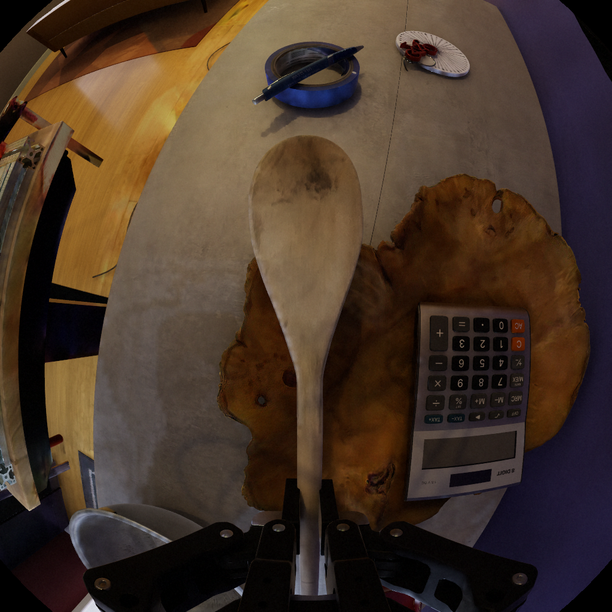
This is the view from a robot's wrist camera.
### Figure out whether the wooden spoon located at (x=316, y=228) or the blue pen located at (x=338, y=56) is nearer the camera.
the wooden spoon

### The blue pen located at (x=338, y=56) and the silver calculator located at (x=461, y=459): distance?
14.3 inches

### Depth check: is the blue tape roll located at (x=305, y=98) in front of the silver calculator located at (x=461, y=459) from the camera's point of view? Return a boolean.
false

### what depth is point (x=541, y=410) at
6.5 inches

